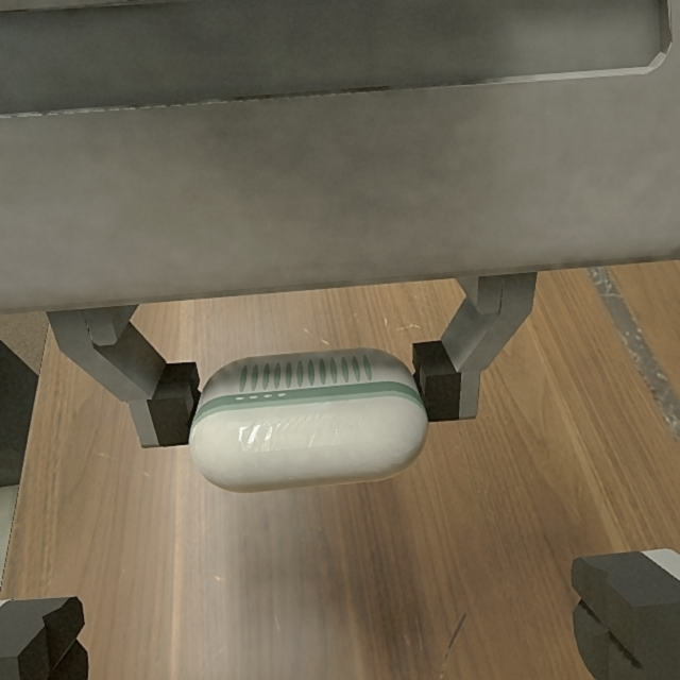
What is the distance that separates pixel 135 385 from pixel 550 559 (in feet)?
1.01

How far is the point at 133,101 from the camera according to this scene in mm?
96

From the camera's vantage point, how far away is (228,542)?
1.145 feet

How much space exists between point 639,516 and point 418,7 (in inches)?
14.34

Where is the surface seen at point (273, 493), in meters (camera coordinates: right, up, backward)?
(-0.045, -0.105, -0.365)

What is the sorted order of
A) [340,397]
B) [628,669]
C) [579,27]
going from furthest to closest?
[340,397], [579,27], [628,669]

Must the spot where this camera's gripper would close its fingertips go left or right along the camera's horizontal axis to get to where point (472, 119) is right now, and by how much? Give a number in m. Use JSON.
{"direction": "right", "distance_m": 0.026}

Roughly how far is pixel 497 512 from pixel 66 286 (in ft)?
1.05

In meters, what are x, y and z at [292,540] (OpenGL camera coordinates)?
(-0.031, -0.131, -0.349)

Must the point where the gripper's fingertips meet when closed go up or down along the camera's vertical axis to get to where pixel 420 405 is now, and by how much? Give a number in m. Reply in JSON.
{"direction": "up", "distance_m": 0.028}

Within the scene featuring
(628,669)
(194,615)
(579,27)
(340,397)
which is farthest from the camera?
(194,615)

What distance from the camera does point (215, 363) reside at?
42.0 centimetres

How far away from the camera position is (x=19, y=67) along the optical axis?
9.3 centimetres

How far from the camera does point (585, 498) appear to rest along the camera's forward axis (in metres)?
0.36

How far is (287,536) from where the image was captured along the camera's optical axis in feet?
1.15

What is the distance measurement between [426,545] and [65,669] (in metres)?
0.30

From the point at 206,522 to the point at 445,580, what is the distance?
0.16 metres

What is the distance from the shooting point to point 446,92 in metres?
0.10

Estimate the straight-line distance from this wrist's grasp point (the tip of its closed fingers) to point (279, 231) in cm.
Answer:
7.0

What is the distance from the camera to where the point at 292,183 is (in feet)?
0.34

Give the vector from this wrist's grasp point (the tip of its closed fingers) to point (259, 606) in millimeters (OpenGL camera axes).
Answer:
(-48, -120, -242)

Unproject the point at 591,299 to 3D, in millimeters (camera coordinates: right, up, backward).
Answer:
(211, 34, -447)

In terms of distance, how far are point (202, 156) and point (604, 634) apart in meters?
0.10

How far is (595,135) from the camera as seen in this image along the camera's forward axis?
0.336ft

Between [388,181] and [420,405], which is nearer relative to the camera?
[388,181]

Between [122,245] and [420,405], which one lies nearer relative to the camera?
[122,245]

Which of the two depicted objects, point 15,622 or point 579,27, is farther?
point 579,27
